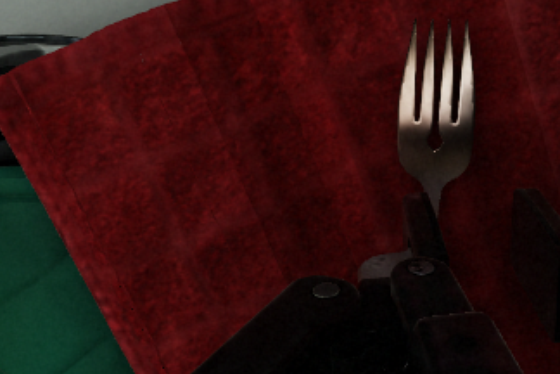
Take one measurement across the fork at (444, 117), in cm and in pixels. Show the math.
Physical size: about 2.6 cm
Endpoints: (397, 117), (475, 117)
Apparent size = 475 - 397 = 78 px
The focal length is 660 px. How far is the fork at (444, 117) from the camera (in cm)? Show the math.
Distance from the camera = focal length * physical size / apparent size = 660 * 2.6 / 78 = 22.0 cm
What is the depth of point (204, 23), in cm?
22.3
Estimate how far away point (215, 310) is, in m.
0.25
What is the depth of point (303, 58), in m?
0.23
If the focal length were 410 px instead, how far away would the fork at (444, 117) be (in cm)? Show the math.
Distance from the camera = focal length * physical size / apparent size = 410 * 2.6 / 78 = 13.7 cm
